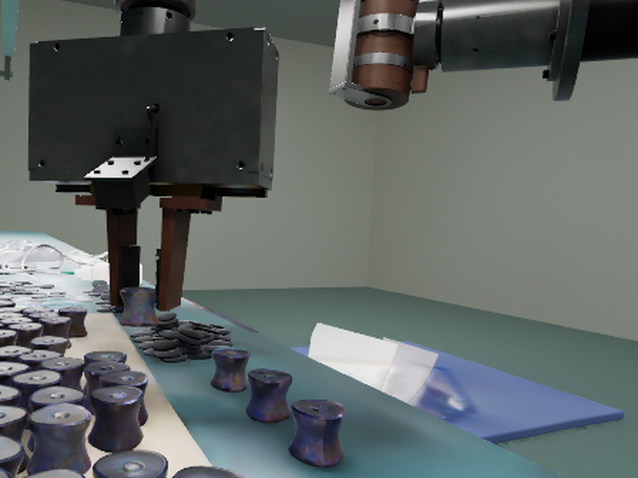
What margin of depth does the spot at pixel x=57, y=123 have over the spot at pixel x=71, y=407 in inches? Format: JSON -> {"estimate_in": 4.1}
What margin of depth does the spot at pixel x=204, y=59 have over the spot at pixel x=239, y=477 in inches? Format: JSON -> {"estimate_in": 5.3}
What distance separates the spot at pixel x=106, y=184 from the camera in inches? Format: JSON -> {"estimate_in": 10.3}
Using depth, how far is the spot at pixel x=106, y=184 from the spot at pixel x=204, y=59 in inches? Format: JSON -> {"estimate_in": 3.4}
How far is the spot at pixel x=220, y=88 from where the picture was taken in inches? Format: JSON -> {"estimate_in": 11.3}
